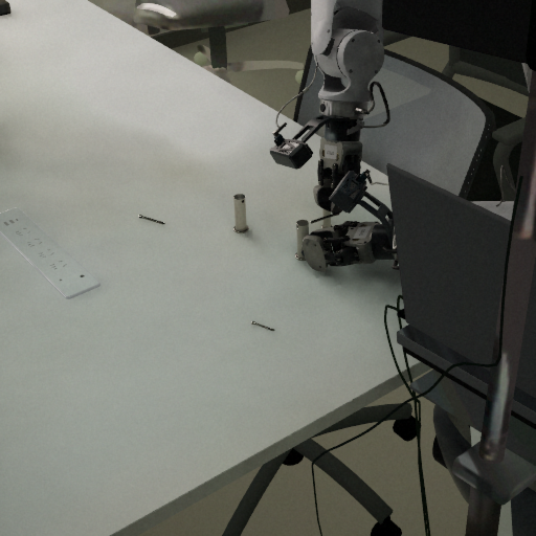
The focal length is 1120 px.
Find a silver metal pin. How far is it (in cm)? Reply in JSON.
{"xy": [242, 225], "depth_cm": 187.4}
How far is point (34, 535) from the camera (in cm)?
135.2
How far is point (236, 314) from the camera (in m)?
1.70
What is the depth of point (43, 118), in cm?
225.0
